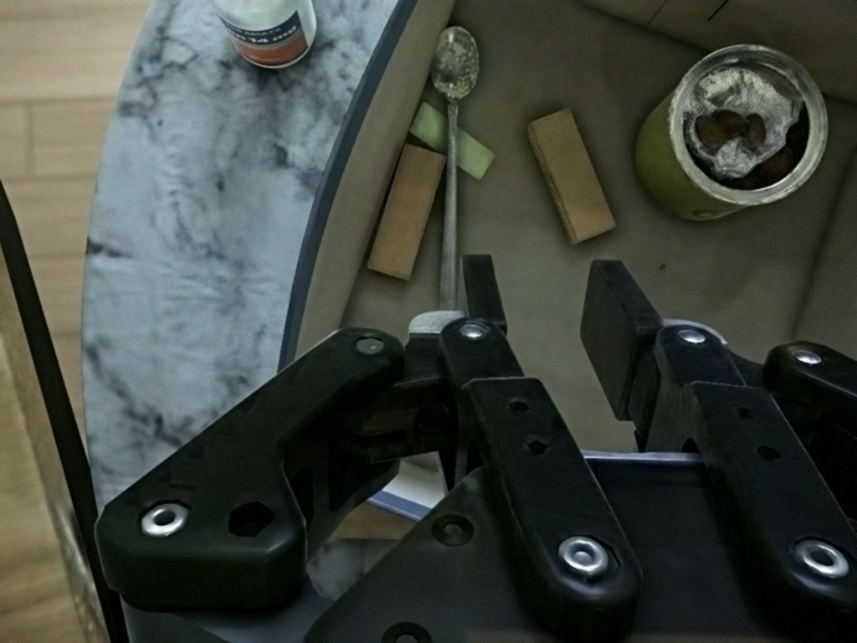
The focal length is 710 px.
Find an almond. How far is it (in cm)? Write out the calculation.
Location: (711, 140)
Edges: (695, 121), (724, 144)
Size in the image = sqrt((724 - 695)**2 + (144 - 121)**2) = 37 px
Real size ~ 2.0 cm
Depth = focal length * real size / size in the image = 710 * 2.0 / 37 = 38.4 cm
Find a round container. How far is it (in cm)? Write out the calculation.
Location: (730, 177)
Edges: (707, 55), (750, 205)
Size in the image = sqrt((750 - 707)**2 + (205 - 55)**2) = 156 px
Real size ~ 8.3 cm
Depth = focal length * real size / size in the image = 710 * 8.3 / 156 = 37.8 cm
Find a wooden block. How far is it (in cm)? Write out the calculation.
Location: (392, 235)
Edges: (387, 273), (425, 149)
Size in the image = sqrt((425 - 387)**2 + (273 - 149)**2) = 130 px
Real size ~ 7.6 cm
Depth = focal length * real size / size in the image = 710 * 7.6 / 130 = 41.5 cm
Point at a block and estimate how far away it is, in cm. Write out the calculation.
Location: (570, 158)
Edges: (546, 116), (594, 235)
Size in the image = sqrt((594 - 546)**2 + (235 - 116)**2) = 128 px
Real size ~ 7.6 cm
Depth = focal length * real size / size in the image = 710 * 7.6 / 128 = 42.2 cm
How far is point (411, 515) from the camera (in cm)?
31.1
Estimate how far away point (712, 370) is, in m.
0.117
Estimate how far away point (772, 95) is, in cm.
39.3
